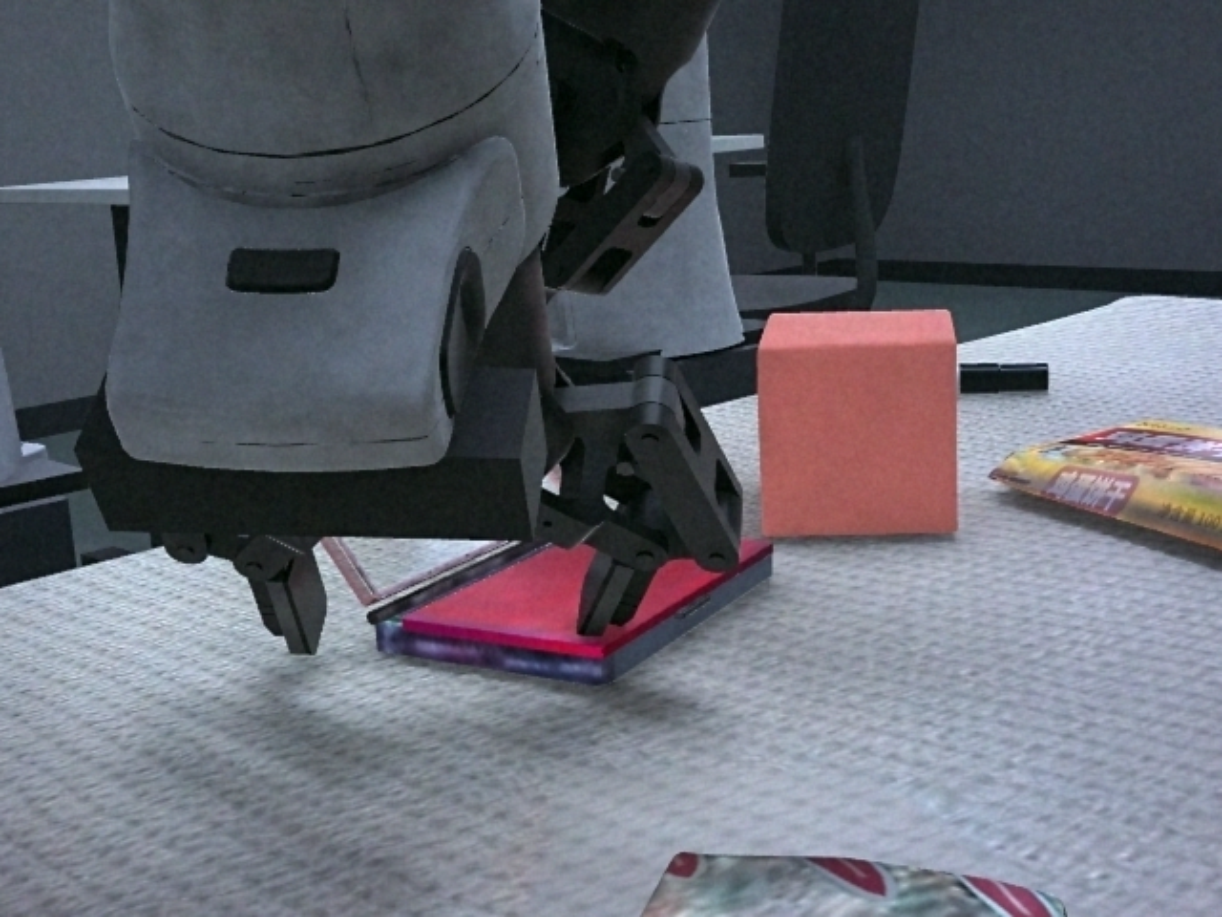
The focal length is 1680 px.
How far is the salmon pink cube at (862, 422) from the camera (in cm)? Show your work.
True size ≈ 7.1 cm
Edge pixels: (758, 425), (956, 421)
Size in pixels = sqrt((956 - 758)^2 + (425 - 421)^2) = 198 px
Depth = focal length * true size / size in pixels = 1680 * 7.1 / 198 = 60.2 cm
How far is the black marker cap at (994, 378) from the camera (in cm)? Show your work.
True size ≈ 4.3 cm
Edge pixels: (960, 378), (1048, 378)
Size in pixels = 1048 - 960 = 88 px
Depth = focal length * true size / size in pixels = 1680 * 4.3 / 88 = 82.1 cm
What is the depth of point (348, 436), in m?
0.310
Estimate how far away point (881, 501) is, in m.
0.608
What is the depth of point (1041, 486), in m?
0.635
